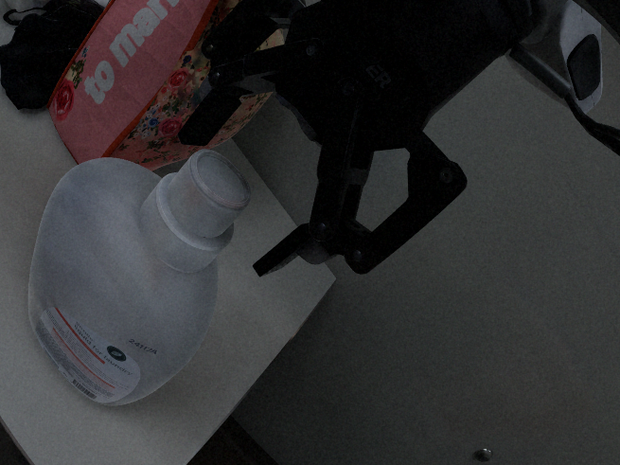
Query: How far away from the viewer does the surface at x=522, y=456 sit?
Options: 14.7 inches | 31.4 inches
Result: 31.4 inches
Query: How far away from the viewer does the surface at x=10, y=312 sit?
Options: 22.3 inches | 10.2 inches | 48.8 inches
Result: 10.2 inches
Query: How far away from the viewer does the surface at x=544, y=58 sit?
Options: 4.5 inches | 6.8 inches
Result: 4.5 inches
Query: How far away from the viewer does the surface at x=379, y=368 sit?
Options: 108.5 inches | 20.2 inches | 35.4 inches | 62.0 inches
Result: 35.4 inches
